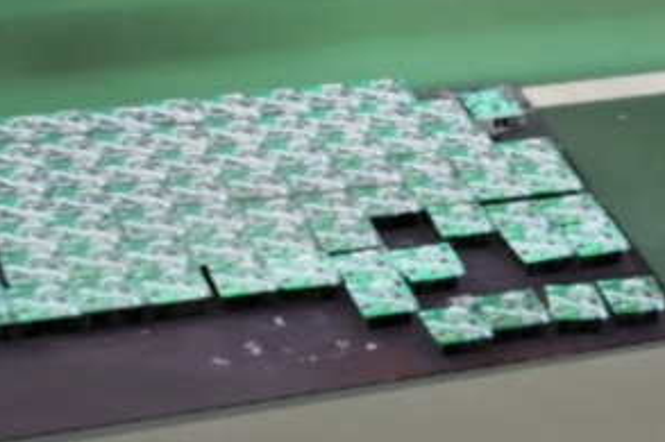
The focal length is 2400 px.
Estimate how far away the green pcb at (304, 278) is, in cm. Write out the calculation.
Physical span ≈ 4.6 cm
Opposite edges: (277, 282), (338, 275)
Apparent span = √((338 − 277)² + (282 − 275)²) = 61 px
Depth = focal length × physical span / apparent span = 2400 × 4.6 / 61 = 181.0 cm
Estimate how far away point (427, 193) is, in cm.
191.9
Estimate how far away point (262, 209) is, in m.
1.874
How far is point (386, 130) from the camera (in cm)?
200.3
